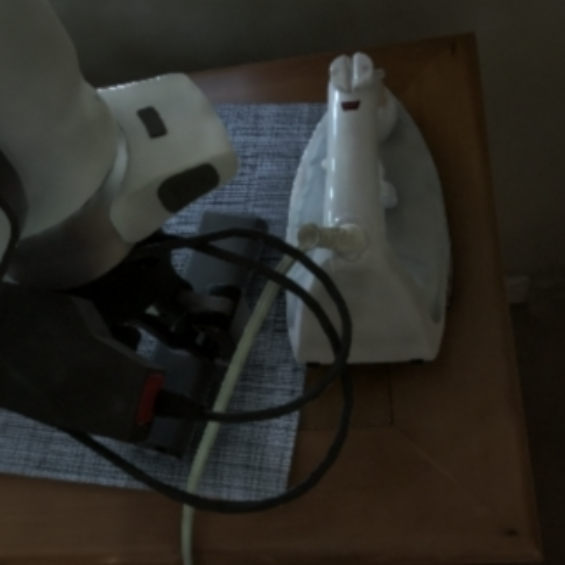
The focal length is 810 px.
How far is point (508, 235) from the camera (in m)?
1.077
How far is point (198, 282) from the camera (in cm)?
58.4
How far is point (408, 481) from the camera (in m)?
0.519
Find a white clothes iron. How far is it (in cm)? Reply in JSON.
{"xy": [373, 140], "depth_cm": 48.8}
